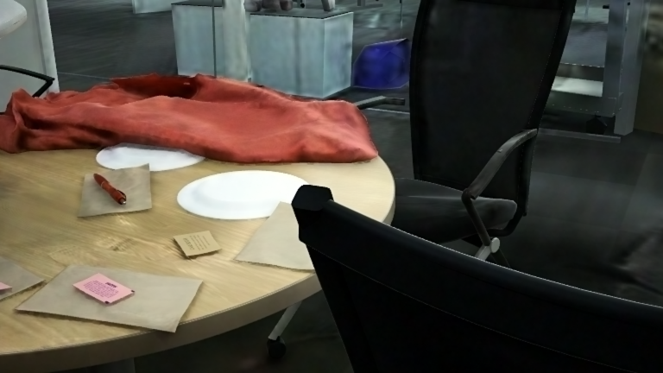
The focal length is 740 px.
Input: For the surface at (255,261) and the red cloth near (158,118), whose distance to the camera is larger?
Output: The red cloth near (158,118).
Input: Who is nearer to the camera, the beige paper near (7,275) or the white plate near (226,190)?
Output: The beige paper.
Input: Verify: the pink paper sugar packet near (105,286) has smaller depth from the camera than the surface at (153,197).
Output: Yes.
